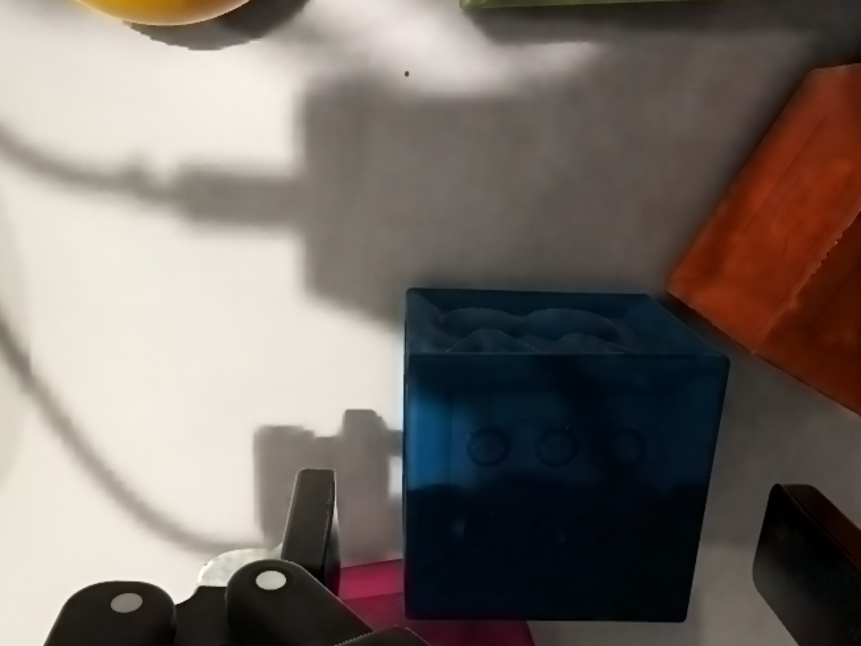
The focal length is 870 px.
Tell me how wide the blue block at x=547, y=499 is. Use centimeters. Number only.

5.5

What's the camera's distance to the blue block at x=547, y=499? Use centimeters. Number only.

16.3

